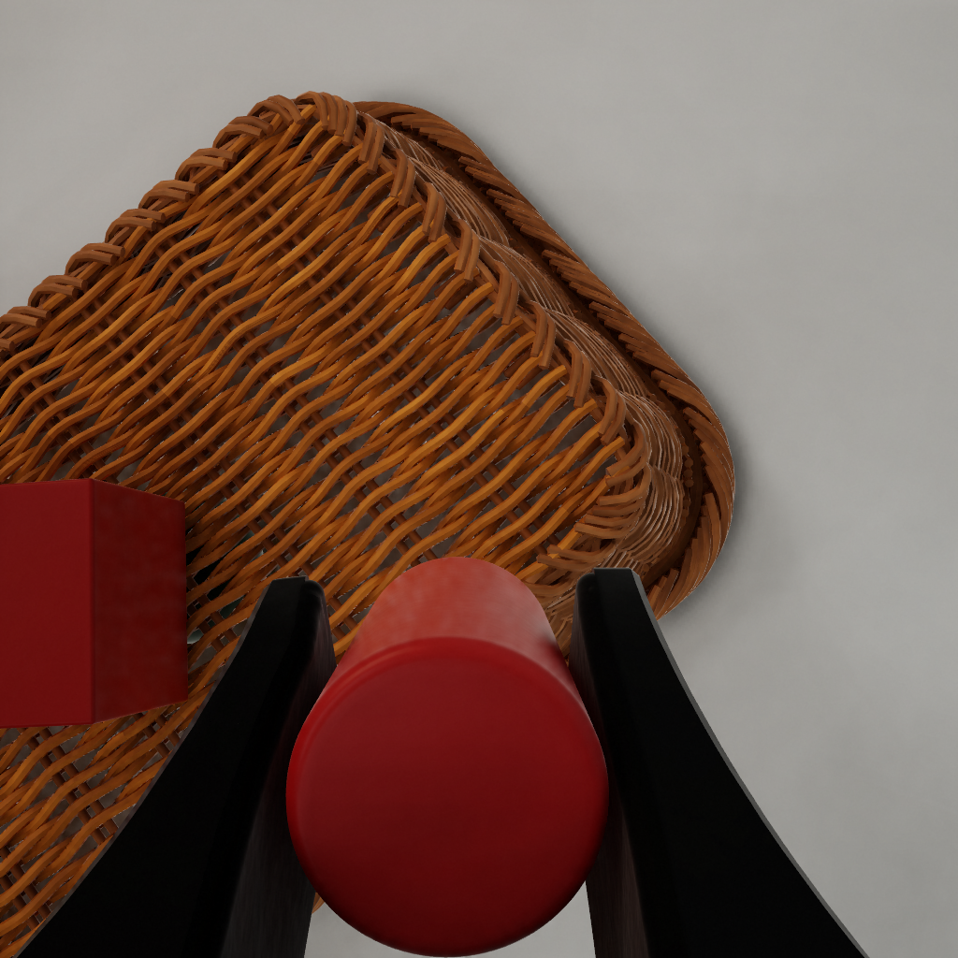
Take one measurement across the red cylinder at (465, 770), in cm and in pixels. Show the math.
Real size ≈ 2.6 cm
Opposite edges: (324, 687), (599, 849)
Size in the image = √((599 − 324)² + (849 − 687)²) = 319 px
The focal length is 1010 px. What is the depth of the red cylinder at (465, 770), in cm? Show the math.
Depth = focal length × real size / size in the image = 1010 × 2.6 / 319 = 8.2 cm
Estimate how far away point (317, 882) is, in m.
0.083
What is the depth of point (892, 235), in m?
0.300
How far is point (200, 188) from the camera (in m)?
0.256
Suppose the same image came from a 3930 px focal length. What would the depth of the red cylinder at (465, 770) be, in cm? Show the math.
Depth = focal length × real size / size in the image = 3930 × 2.6 / 319 = 32.0 cm
